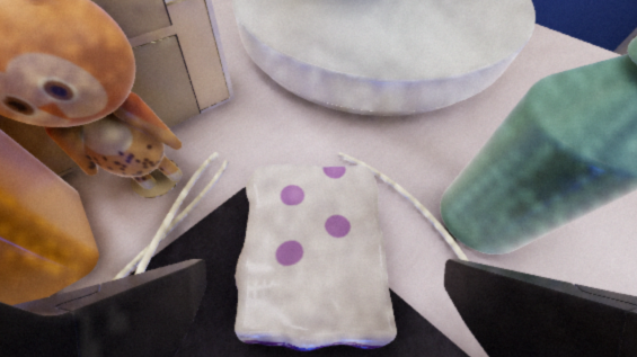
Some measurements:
Question: sideways + vertical offset from gripper axis to the off-white cable located at [161, 230]
[1] left 0.071 m, up 0.008 m
[2] right 0.071 m, up 0.008 m
Answer: 1

Question: sideways + vertical offset from gripper axis to the spot at pixel [359, 12]
[1] left 0.027 m, up 0.127 m
[2] right 0.027 m, down 0.127 m
[3] left 0.027 m, down 0.127 m
[4] right 0.027 m, up 0.127 m
Answer: 4

Question: sideways + vertical offset from gripper axis to the spot at pixel [413, 279]
[1] right 0.042 m, down 0.015 m
[2] left 0.042 m, down 0.015 m
Answer: 1

Question: In this picture, the spot at pixel [44, 268] is left of the gripper or right?
[1] right
[2] left
Answer: 2

